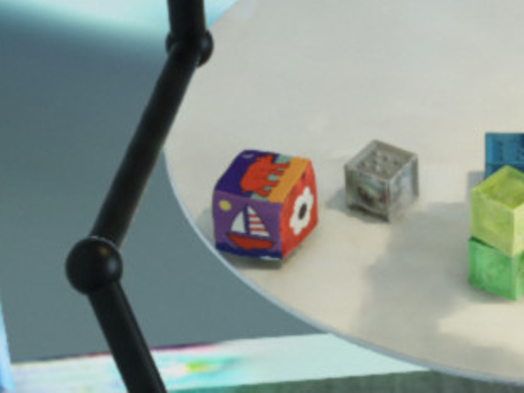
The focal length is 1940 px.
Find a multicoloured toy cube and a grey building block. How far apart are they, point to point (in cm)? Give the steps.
Multicoloured toy cube: pixel (267, 194), depth: about 187.2 cm
Grey building block: pixel (378, 166), depth: about 195.7 cm
Gap across the image: about 10.9 cm
Depth gap = 195.7 - 187.2 = 8.5 cm
Straight-line distance = sqrt(gap across the image^2 + depth gap^2) = sqrt(10.9^2 + 8.5^2) = 13.8 cm
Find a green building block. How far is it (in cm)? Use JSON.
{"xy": [504, 277], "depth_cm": 185.3}
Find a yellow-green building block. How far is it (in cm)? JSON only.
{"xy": [511, 209], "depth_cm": 179.7}
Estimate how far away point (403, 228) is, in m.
1.956
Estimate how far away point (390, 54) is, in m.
2.232
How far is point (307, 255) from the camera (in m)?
1.921
